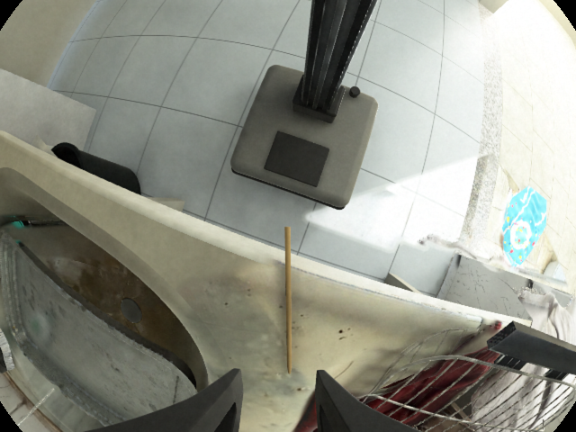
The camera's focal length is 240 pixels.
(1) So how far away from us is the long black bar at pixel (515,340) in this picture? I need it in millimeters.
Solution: 87
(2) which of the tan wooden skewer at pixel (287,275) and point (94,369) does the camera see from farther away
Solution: point (94,369)
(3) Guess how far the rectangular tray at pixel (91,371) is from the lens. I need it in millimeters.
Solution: 213
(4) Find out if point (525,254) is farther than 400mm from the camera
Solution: yes
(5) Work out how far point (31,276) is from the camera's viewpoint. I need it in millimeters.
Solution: 208
